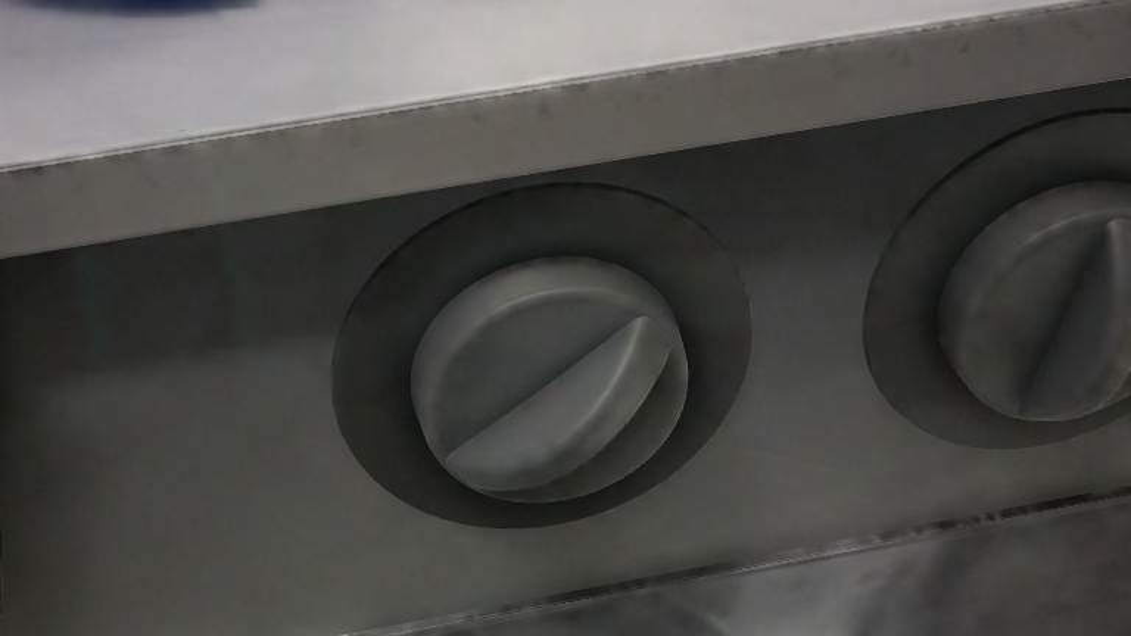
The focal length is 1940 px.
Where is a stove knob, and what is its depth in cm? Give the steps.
Position in the image: (567, 396)
Opposite edges: (419, 423), (680, 336)
Size in pixels = sqrt((680 - 419)^2 + (423 - 336)^2) = 275 px
Physical size: about 3.6 cm
Distance from the camera = focal length * physical size / size in pixels = 1940 * 3.6 / 275 = 25.4 cm
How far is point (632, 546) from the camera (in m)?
0.289
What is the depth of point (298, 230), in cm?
24.4
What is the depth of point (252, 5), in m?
0.252
